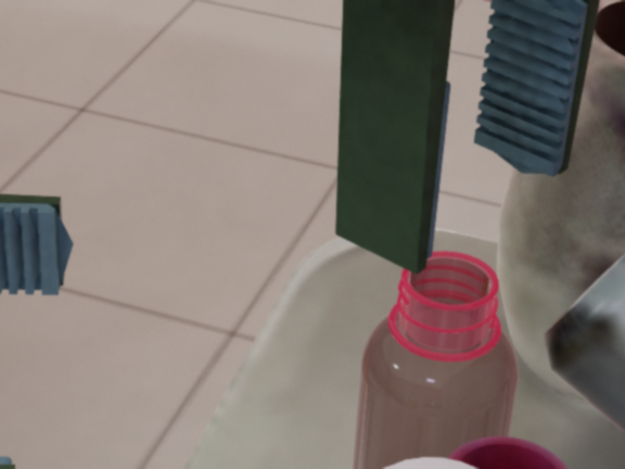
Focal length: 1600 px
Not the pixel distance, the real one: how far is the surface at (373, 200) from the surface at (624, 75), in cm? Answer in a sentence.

It comes to 11.3 cm.

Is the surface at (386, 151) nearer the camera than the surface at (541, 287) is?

yes

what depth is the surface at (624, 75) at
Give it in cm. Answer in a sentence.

It's 44.1 cm away.

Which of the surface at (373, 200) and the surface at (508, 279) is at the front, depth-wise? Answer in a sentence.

The surface at (373, 200) is nearer.

